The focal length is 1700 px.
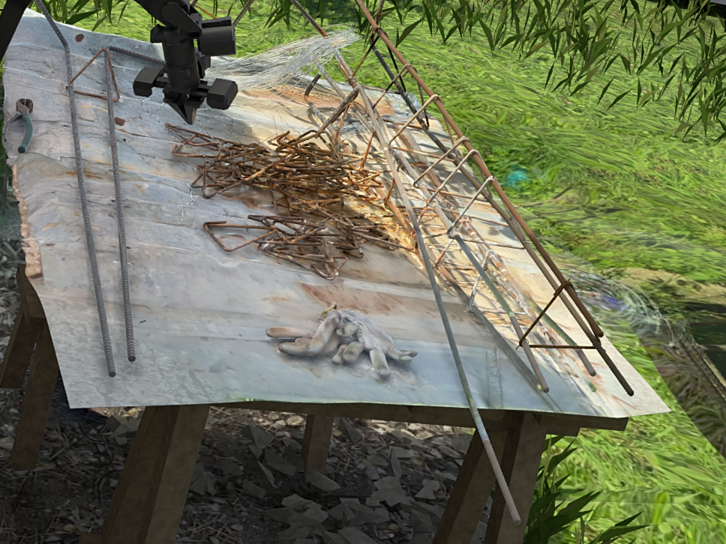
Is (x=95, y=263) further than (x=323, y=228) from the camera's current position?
No

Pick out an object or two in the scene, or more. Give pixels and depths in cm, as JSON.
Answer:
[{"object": "work glove", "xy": [327, 344], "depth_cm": 278.0}, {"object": "rusty rebar", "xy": [596, 345], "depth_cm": 279.5}, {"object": "silver tie wire coil", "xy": [280, 75], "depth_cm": 367.5}, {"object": "rusty stirrup", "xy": [303, 151], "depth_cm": 327.7}]

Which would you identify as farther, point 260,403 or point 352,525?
point 352,525

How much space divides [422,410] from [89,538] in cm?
69.5

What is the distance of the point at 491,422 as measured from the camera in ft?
9.969

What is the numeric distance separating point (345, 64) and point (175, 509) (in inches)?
50.04

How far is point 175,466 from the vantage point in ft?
9.238

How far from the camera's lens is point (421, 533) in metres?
4.001

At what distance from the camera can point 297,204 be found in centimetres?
329.3

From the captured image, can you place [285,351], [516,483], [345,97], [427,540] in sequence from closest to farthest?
1. [285,351]
2. [516,483]
3. [345,97]
4. [427,540]

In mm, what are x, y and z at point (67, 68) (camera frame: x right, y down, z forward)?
(-632, -435, 3639)

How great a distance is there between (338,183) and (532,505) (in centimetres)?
128.0

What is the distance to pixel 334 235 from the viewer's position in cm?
319.2

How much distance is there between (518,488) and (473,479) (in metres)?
0.167

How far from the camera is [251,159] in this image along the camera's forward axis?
3381 millimetres

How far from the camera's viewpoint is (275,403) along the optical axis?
2889mm

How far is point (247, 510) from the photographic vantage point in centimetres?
395.4

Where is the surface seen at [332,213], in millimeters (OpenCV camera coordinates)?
(-59, -114, 3289)
